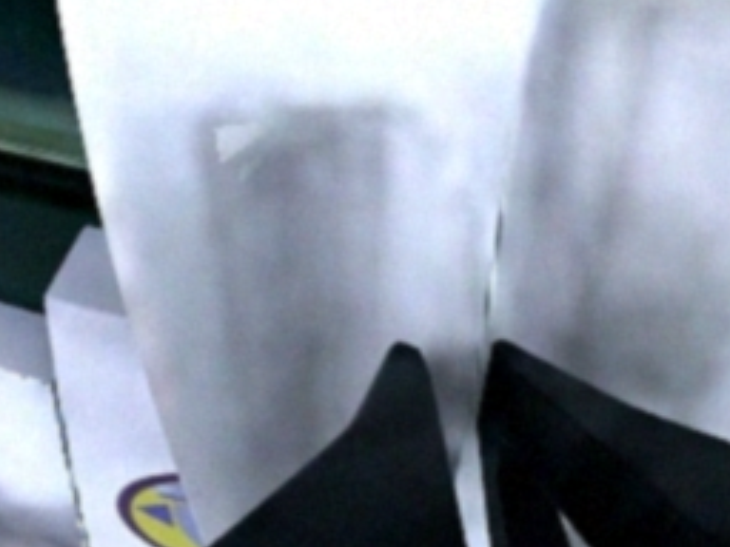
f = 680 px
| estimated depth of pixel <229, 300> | 7 centimeters |
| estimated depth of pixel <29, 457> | 25 centimeters |
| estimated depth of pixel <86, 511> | 22 centimeters |
